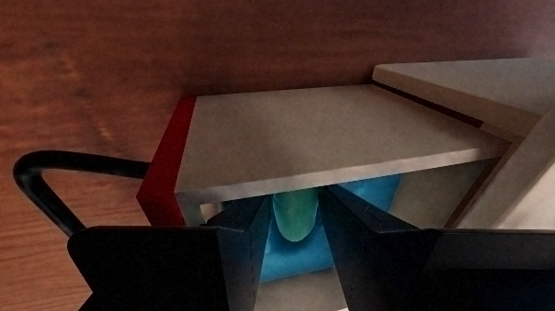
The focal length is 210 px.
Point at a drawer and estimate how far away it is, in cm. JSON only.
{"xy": [275, 149], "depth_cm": 7.1}
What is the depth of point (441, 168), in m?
0.094
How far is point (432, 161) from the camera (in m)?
0.069
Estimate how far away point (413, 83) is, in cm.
10.2
